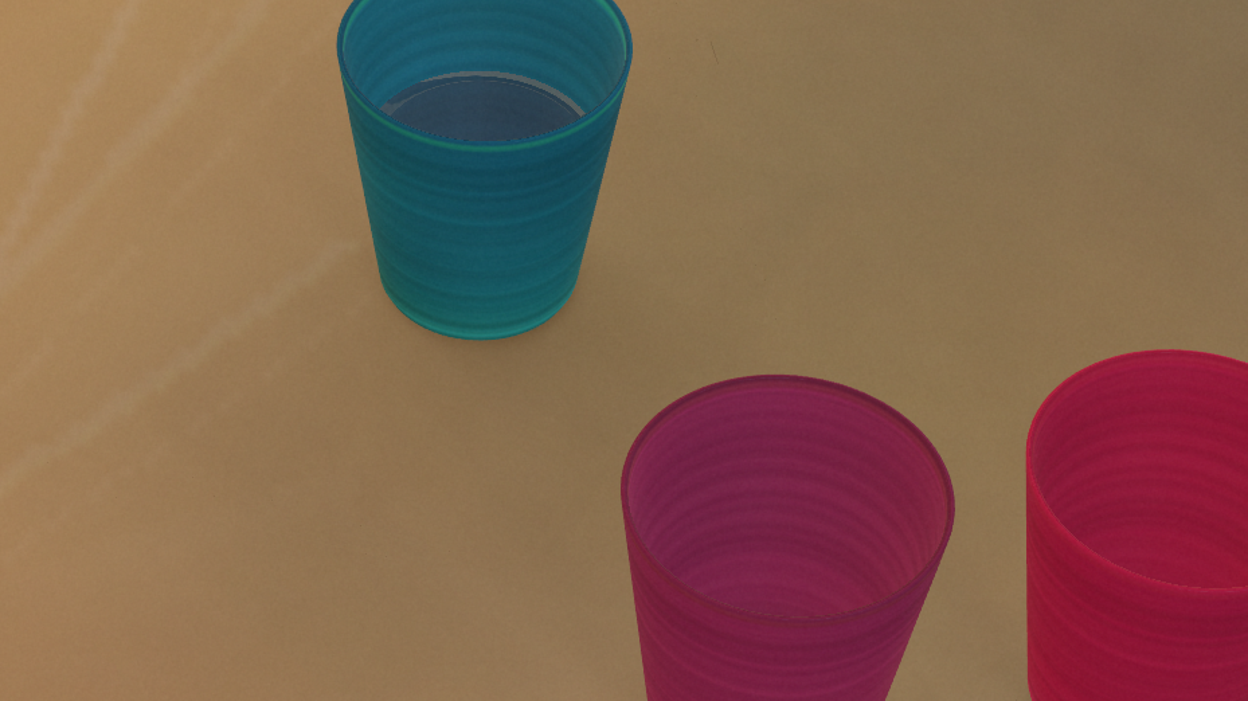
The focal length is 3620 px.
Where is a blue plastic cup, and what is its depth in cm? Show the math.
Pixel: (486, 136)
Edges: (357, 157), (607, 157)
Size in the image = 607 - 357 = 250 px
Physical size ≈ 6.4 cm
Depth = focal length × physical size / size in the image = 3620 × 6.4 / 250 = 92.7 cm
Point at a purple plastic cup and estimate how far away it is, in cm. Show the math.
Pixel: (740, 510)
Edges: (624, 527), (909, 640)
Size in the image = √((909 - 624)² + (640 - 527)²) = 307 px
Physical size ≈ 7.1 cm
Depth = focal length × physical size / size in the image = 3620 × 7.1 / 307 = 83.7 cm
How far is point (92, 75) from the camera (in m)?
1.040
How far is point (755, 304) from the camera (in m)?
0.978
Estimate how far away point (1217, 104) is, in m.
1.032
